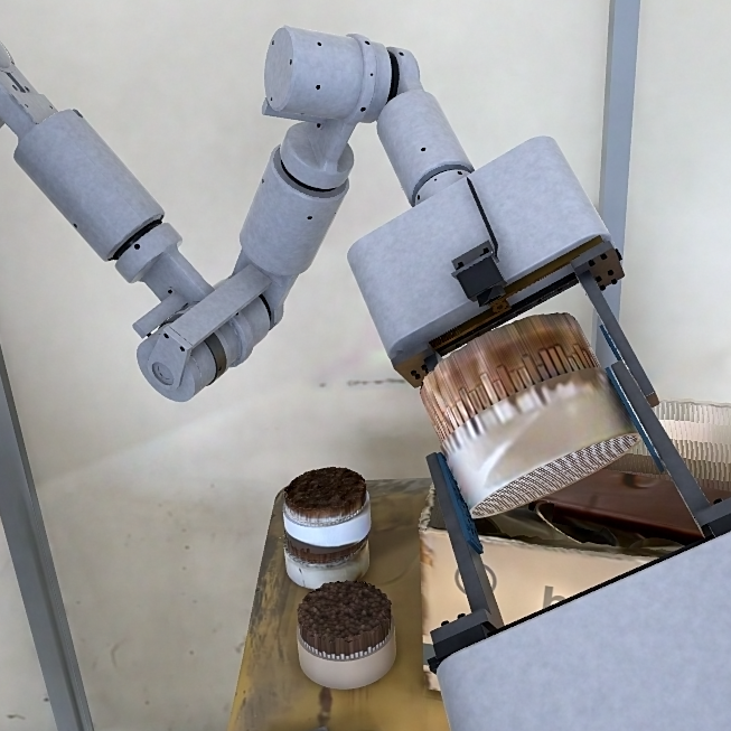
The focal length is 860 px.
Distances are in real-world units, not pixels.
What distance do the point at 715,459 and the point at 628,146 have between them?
575 mm

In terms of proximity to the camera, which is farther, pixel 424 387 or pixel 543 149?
pixel 543 149

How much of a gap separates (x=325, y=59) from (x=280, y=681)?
573mm

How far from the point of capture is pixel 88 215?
0.761 meters

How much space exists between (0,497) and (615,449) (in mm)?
1416

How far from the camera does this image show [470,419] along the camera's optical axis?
1.355ft

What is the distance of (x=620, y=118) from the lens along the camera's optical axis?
4.266 feet

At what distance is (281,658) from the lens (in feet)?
2.849

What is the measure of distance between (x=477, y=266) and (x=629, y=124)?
916 millimetres

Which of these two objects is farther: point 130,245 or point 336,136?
point 130,245

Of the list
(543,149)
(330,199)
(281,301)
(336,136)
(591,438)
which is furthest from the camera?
(281,301)

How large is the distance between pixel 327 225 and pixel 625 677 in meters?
0.499

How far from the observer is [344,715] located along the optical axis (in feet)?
2.606

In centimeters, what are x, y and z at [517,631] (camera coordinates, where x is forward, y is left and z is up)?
(35.3, -6.2, -10.9)

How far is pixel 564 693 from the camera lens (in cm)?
33.0

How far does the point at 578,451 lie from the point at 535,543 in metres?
0.334

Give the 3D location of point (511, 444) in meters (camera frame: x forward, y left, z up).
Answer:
(0.400, -0.068, -0.037)

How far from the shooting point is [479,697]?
13.59 inches

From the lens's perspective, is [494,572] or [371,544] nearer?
[494,572]

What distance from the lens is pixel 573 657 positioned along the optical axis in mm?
336

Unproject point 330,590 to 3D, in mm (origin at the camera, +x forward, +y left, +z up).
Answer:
(872, 35, -227)

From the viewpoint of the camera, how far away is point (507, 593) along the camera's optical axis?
0.741 meters

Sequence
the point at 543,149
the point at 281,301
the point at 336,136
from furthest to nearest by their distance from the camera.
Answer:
the point at 281,301 → the point at 336,136 → the point at 543,149
